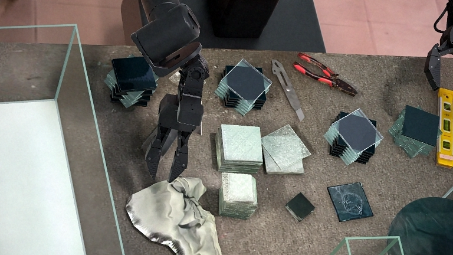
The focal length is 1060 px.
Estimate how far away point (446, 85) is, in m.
2.751
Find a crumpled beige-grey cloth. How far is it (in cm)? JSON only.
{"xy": [183, 226], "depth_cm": 229.5}
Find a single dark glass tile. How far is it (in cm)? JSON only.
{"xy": [347, 196], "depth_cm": 248.4}
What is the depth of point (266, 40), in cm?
323.3
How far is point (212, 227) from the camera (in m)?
2.333
